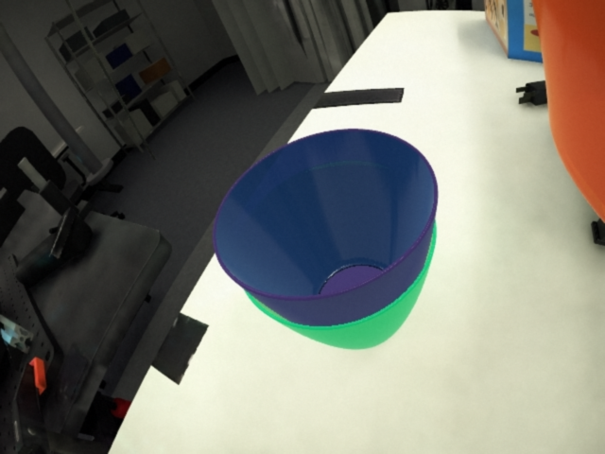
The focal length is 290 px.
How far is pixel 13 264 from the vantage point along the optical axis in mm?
342

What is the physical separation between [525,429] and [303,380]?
12.7 cm

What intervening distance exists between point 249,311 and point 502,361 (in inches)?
6.35

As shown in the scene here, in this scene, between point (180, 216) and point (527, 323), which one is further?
point (180, 216)

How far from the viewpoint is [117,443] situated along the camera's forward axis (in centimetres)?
14.3

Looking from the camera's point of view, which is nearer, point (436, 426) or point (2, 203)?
point (436, 426)

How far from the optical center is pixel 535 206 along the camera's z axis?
0.159 m

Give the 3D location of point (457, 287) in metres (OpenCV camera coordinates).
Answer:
(0.092, 0.036, 0.151)

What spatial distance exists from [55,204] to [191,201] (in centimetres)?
149.7

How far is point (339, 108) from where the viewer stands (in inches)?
12.56

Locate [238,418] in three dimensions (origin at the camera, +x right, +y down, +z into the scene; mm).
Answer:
(-38, 114, 142)

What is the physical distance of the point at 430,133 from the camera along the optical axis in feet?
0.791

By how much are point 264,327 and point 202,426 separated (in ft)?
0.260

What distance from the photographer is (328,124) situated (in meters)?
0.303

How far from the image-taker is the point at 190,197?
1.775m

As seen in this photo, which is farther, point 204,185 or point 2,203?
point 204,185

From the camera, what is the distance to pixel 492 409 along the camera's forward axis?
0.102 metres
